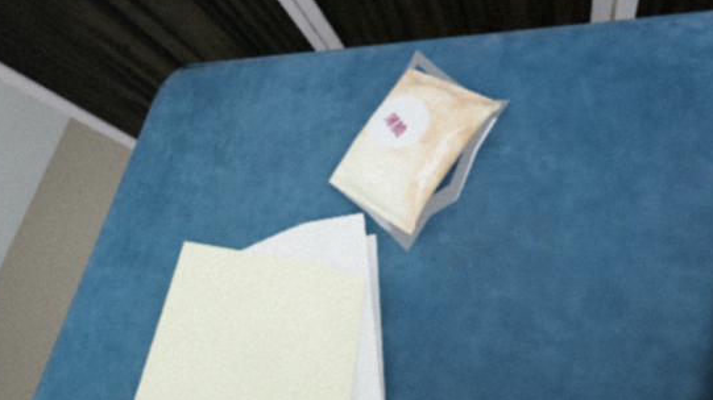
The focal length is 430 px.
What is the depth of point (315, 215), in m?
0.396
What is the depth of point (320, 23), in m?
0.639
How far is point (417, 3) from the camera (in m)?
0.581
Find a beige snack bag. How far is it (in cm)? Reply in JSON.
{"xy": [403, 158], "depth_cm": 34.6}
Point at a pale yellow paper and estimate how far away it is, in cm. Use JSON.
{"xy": [273, 367], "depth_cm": 35.5}
